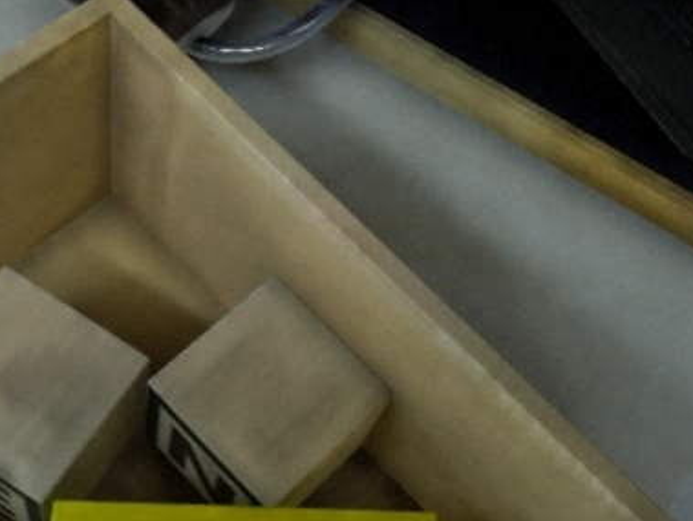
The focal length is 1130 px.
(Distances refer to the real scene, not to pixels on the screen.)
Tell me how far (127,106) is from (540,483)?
94mm

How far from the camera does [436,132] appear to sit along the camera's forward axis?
25.5 cm

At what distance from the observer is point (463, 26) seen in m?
0.250

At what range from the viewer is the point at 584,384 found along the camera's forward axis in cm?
23.4

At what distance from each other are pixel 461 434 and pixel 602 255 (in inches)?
3.30

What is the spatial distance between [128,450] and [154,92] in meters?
0.066

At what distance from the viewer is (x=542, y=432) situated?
16.1 cm

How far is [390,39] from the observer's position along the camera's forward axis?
0.820 feet

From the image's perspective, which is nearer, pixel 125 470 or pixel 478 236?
pixel 125 470

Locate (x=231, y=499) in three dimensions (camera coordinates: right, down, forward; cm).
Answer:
(-1.9, 4.0, 18.8)

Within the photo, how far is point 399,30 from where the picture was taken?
24.8cm

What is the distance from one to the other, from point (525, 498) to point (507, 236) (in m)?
0.081

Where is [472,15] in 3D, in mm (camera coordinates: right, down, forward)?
(28, -54, 252)

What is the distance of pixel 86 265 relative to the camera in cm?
22.0

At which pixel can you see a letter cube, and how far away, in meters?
(35, 437), 0.172 meters

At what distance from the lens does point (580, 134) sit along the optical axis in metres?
0.245

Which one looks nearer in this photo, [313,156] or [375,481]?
[375,481]
